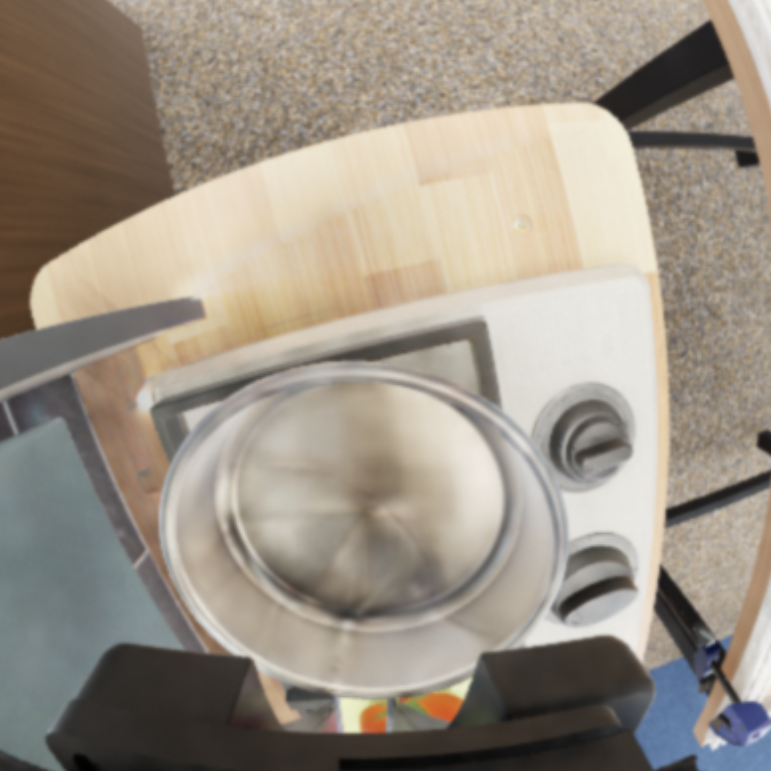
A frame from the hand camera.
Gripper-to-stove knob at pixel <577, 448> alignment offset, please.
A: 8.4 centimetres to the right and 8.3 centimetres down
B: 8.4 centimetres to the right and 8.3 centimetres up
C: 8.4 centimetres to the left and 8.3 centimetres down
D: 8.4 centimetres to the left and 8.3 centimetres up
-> B: 8.4 centimetres to the right and 8.3 centimetres up
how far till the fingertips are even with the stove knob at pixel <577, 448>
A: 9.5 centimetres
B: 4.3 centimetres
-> B: 4.3 centimetres
